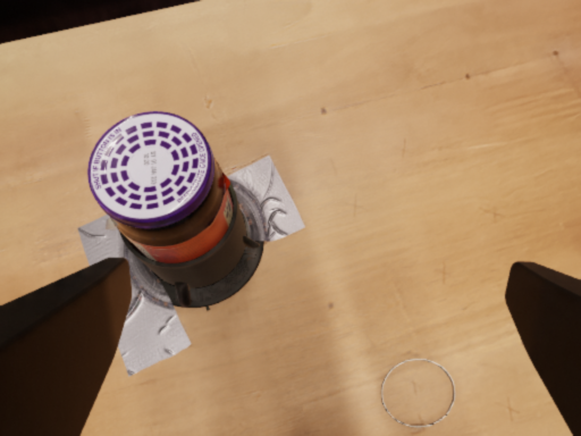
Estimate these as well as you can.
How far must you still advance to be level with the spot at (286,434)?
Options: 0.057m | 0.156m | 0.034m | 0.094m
0.156m
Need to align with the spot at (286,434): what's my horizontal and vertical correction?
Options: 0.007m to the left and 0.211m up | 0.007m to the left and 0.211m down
0.007m to the left and 0.211m down
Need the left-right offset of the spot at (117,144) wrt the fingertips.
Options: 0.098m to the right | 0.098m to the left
0.098m to the left
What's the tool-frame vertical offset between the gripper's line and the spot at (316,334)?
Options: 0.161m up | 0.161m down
0.161m down
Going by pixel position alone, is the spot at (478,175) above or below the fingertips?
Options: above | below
above
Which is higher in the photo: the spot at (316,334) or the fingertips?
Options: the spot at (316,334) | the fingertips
the fingertips
